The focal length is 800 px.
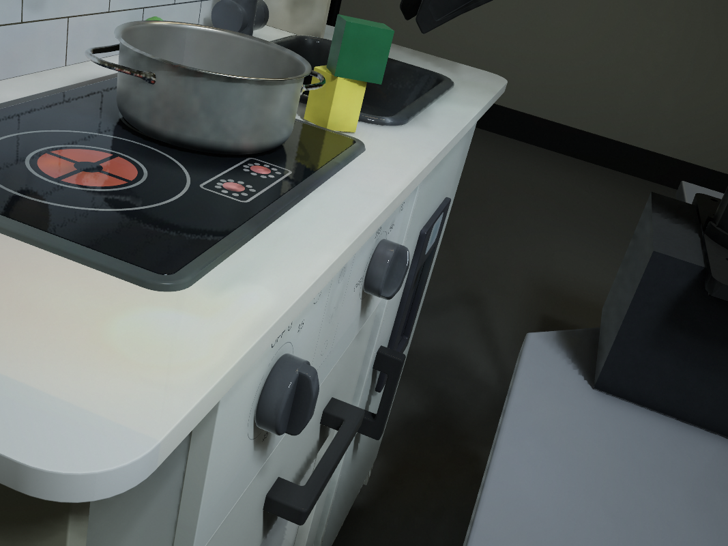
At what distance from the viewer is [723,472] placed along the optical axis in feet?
1.696

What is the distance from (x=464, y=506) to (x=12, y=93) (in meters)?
0.814

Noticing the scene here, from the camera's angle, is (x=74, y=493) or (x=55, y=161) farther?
(x=55, y=161)

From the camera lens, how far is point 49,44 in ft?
1.825

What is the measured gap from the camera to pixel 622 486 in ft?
1.571

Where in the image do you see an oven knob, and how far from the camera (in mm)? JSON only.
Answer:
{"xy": [387, 254], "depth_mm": 536}

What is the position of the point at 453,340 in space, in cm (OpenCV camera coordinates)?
(16.7, 12.7, 148.8)

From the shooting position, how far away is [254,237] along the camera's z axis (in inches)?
15.76

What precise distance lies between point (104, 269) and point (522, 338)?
1297 mm

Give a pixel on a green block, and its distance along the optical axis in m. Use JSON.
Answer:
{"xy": [360, 37], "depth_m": 0.556}

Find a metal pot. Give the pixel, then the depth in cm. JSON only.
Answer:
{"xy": [250, 89], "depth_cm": 45.7}

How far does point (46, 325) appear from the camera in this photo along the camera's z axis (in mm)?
294

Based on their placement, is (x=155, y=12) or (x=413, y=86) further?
(x=413, y=86)

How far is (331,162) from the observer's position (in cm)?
51.5

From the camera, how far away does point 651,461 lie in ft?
1.671

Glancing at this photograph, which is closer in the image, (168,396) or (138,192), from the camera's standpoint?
(168,396)

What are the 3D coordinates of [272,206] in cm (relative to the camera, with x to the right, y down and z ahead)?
(-4.9, -3.6, 43.0)

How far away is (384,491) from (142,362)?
2.764 ft

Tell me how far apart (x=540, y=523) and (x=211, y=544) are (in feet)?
0.575

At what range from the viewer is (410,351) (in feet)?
4.652
